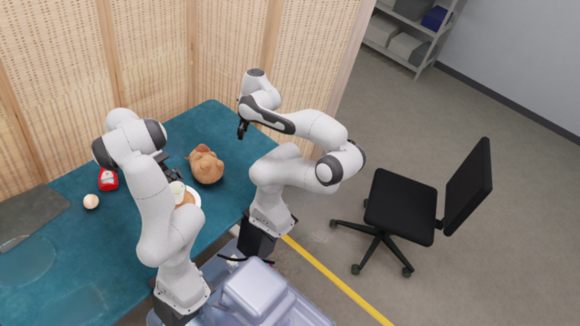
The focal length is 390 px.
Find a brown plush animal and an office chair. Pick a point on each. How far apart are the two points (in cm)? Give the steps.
Brown plush animal: pixel (202, 154), depth ≈ 186.8 cm
Office chair: pixel (416, 200), depth ≈ 243.0 cm
Gap in the image plane ≈ 122.5 cm
Depth gap = 243.0 - 186.8 = 56.2 cm
Distance = sqrt(gap in the image plane^2 + depth gap^2) = sqrt(122.5^2 + 56.2^2) = 134.8 cm
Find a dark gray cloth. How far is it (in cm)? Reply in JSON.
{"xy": [22, 214], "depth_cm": 161.0}
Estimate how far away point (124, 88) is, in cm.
211.7
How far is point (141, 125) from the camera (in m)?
1.176
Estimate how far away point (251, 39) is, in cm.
207.1
